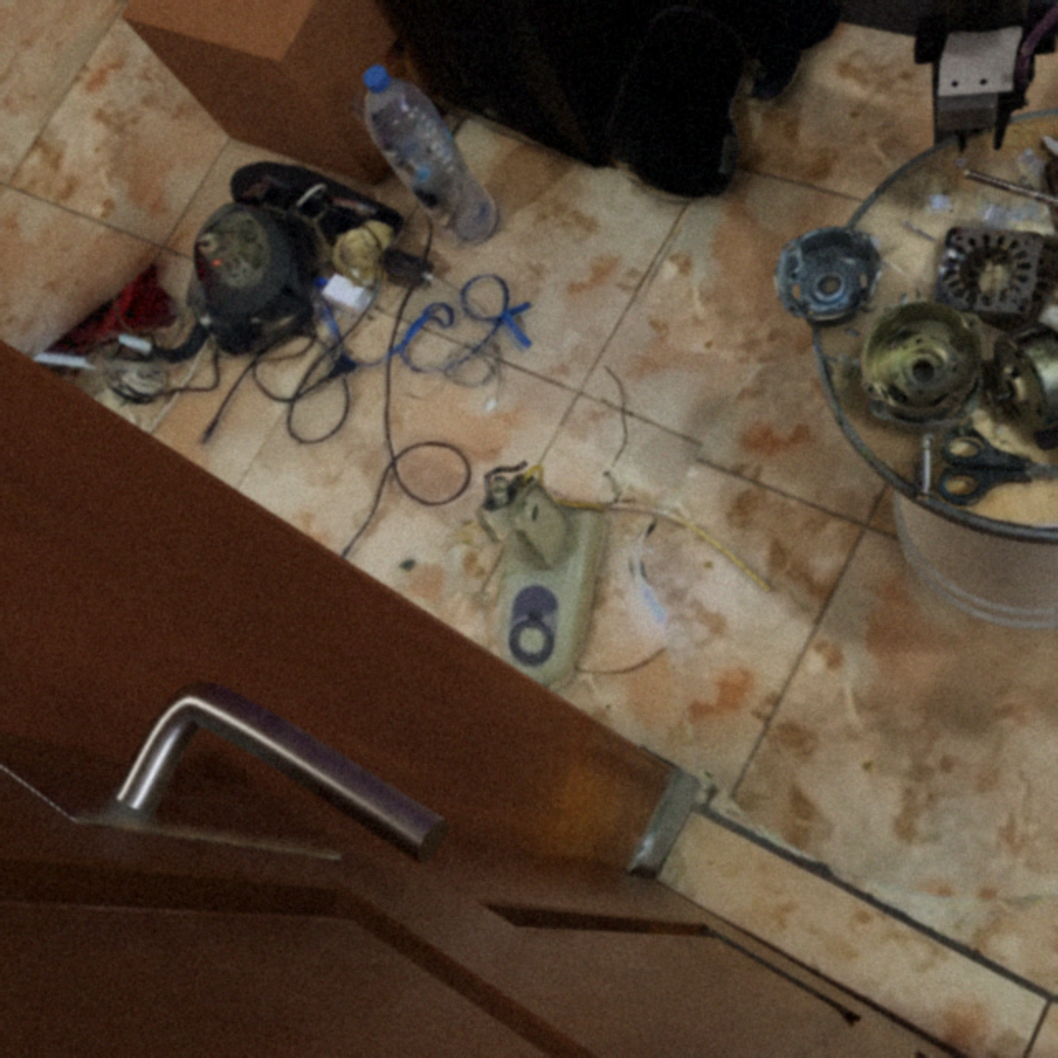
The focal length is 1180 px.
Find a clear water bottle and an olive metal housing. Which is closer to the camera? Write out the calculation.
Clear water bottle: at (432, 164), depth ≈ 158.0 cm
Olive metal housing: at (957, 374), depth ≈ 93.3 cm
Compare the depths: 93.3 < 158.0
Closer: olive metal housing
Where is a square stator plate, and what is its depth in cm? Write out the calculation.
Position in the image: (1029, 258)
Opposite edges: (940, 260), (1034, 279)
Span in the image = √((1034 - 940)² + (279 - 260)²) = 96 px
True span ≈ 7.5 cm
Distance from the camera = focal length · true span / span in the image = 1180 · 7.5 / 96 = 92.2 cm
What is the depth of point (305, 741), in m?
0.403
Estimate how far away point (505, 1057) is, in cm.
38.6
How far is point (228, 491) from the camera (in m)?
0.494
